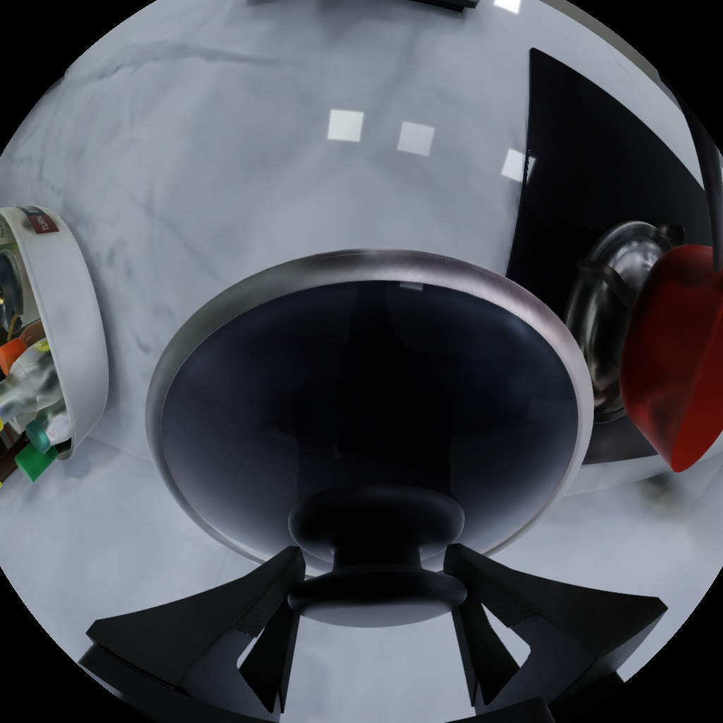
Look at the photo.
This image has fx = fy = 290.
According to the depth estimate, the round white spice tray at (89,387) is 0.182 m from the camera.
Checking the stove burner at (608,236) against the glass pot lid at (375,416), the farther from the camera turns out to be the stove burner.
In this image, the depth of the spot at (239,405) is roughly 0.075 m.
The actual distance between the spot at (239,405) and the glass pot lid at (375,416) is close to 0.038 m.
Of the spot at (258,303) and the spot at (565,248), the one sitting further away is the spot at (565,248).
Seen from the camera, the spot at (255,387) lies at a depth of 0.073 m.
